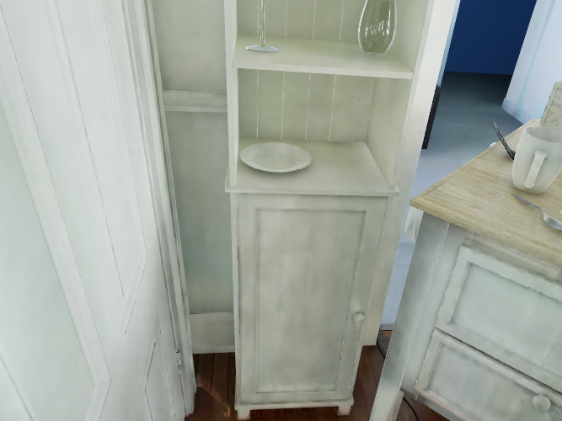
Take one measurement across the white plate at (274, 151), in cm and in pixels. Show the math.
Physical span ≈ 17.2 cm
Edge pixels: (240, 157), (311, 157)
Span in the image = 311 - 240 = 71 px
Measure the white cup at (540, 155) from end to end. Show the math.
Physical span ≈ 13.4 cm
Edge pixels: (527, 191), (551, 128)
Span in the image = sqrt((551 - 527)^2 + (191 - 128)^2) = 67 px
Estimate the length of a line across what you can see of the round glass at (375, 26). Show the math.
Physical span ≈ 7.8 cm
Edge pixels: (358, 26), (396, 26)
Span in the image = 396 - 358 = 38 px
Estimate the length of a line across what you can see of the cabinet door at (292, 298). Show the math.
Physical span ≈ 34.1 cm
Edge pixels: (239, 298), (367, 298)
Span in the image = 367 - 239 = 128 px
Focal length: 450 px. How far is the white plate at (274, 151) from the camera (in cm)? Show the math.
Depth = focal length * physical span / span in the image = 450 * 17.2 / 71 = 109.0 cm
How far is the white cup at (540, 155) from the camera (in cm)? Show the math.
Depth = focal length * physical span / span in the image = 450 * 13.4 / 67 = 90.0 cm
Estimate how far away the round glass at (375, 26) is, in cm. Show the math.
Depth = focal length * physical span / span in the image = 450 * 7.8 / 38 = 92.4 cm
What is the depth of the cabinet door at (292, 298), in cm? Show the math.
Depth = focal length * physical span / span in the image = 450 * 34.1 / 128 = 119.9 cm
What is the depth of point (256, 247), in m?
1.073
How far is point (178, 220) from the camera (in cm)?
136.3
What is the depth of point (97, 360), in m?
0.649
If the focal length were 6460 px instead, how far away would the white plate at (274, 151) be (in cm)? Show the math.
Depth = focal length * physical span / span in the image = 6460 * 17.2 / 71 = 1565.0 cm
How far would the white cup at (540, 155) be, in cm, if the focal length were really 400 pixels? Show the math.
Depth = focal length * physical span / span in the image = 400 * 13.4 / 67 = 80.0 cm
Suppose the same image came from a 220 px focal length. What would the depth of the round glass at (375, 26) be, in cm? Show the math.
Depth = focal length * physical span / span in the image = 220 * 7.8 / 38 = 45.2 cm
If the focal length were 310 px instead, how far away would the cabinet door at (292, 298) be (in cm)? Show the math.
Depth = focal length * physical span / span in the image = 310 * 34.1 / 128 = 82.6 cm
